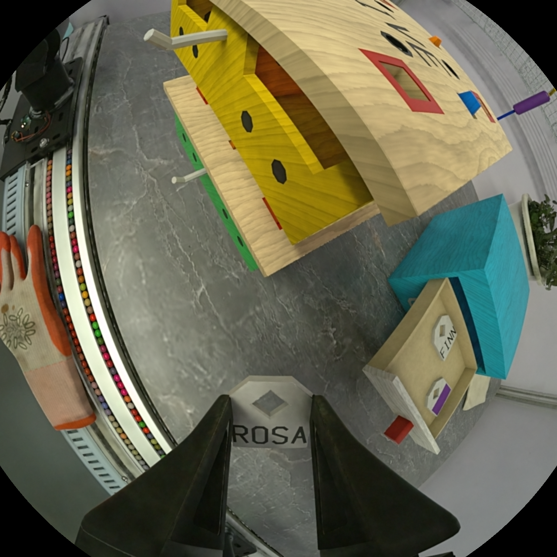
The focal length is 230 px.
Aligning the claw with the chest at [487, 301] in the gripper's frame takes 19.6 cm right and 1.1 cm up.
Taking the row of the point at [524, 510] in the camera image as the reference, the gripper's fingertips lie above it.
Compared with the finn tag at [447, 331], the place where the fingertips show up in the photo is lower.
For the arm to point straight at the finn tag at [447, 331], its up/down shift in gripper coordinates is 4.1 cm down.
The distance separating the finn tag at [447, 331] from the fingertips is 21.6 cm.
